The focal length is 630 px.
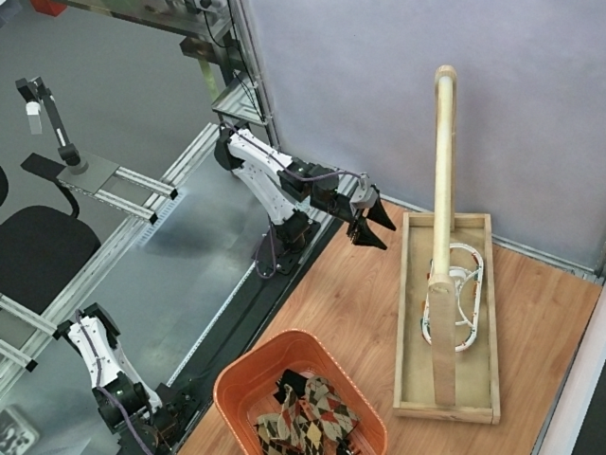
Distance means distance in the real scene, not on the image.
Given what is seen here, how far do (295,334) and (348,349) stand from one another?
0.195 metres

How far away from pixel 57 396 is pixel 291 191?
0.841 metres

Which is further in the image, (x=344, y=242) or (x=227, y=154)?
(x=344, y=242)

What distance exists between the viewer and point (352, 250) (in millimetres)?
1795

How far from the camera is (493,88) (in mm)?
1409

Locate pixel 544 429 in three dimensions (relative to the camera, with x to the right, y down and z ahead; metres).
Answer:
(0.553, 0.462, 1.434)

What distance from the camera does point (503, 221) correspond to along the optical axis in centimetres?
174.1

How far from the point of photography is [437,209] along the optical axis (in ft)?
3.702

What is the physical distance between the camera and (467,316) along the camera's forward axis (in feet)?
5.286

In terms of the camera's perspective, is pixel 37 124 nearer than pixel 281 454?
No

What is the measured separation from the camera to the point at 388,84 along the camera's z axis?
1582mm

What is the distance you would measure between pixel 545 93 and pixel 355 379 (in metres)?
0.802

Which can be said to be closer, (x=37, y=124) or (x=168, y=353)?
(x=168, y=353)

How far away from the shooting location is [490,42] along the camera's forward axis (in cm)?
132.0

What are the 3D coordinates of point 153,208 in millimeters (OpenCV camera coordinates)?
(-478, -62, 2010)

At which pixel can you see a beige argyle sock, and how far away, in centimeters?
[314,391], 154.1 centimeters

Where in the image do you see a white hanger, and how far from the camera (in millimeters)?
(477, 274), 1636 millimeters

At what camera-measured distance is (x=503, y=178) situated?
5.290 feet

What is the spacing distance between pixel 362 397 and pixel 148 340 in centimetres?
66.6
